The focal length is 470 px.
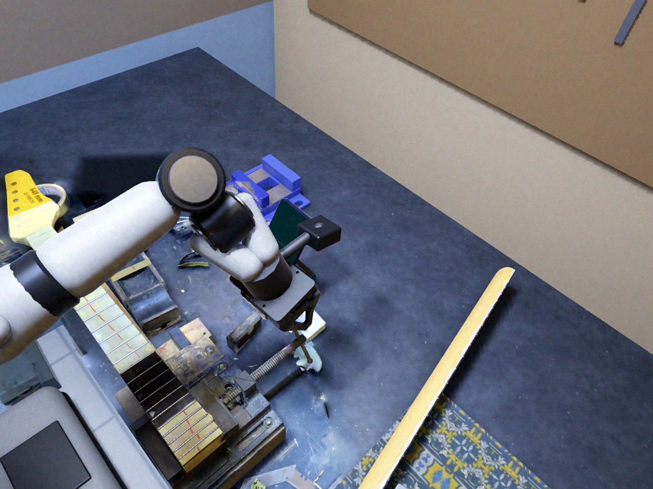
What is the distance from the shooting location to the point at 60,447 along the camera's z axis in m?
1.23

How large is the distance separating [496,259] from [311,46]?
0.94m

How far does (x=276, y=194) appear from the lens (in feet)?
3.17

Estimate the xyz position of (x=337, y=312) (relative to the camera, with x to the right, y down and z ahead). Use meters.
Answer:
(0.019, 0.119, 0.819)

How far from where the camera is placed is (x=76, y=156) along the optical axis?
3.426ft

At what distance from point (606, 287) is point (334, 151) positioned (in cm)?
73.8

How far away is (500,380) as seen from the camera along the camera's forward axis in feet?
2.48

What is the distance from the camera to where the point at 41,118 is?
1.12m

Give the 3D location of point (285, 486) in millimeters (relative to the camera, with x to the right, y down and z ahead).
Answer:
(-54, 325, 633)

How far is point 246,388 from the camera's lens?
0.63m

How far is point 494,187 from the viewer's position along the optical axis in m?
1.24

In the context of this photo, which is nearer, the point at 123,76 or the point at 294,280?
the point at 294,280

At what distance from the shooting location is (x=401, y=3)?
1150 mm

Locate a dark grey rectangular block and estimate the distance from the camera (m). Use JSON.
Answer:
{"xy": [236, 342], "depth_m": 0.735}

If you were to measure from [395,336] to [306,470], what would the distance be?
10.16 inches

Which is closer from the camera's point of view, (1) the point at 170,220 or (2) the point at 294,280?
(1) the point at 170,220

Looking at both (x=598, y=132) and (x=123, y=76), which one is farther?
(x=123, y=76)

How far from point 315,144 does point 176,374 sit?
647 mm
